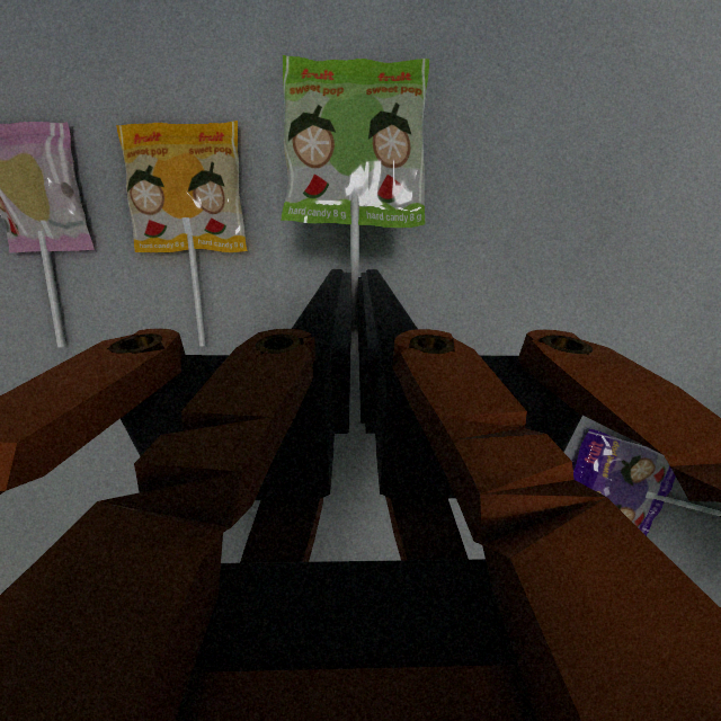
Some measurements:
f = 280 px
Q1. depth from camera for the pink flat wrapped lollipop located at <47, 180>
A1. 13.5 cm.

Q2. Which has more distance from the camera: the orange flat wrapped lollipop located at <177, 175> or the green flat wrapped lollipop located at <365, 153>?
A2. The orange flat wrapped lollipop.

Q3. From the camera, how far is the point at <448, 60>?
A3. 14.0 cm.

Q4. Work out which of the point at <89, 647> and the point at <311, 7> is closer to the camera.
A4. The point at <89, 647>.

Q5. Could you estimate how far the point at <318, 119> is from the camera?
A5. 9.9 cm.

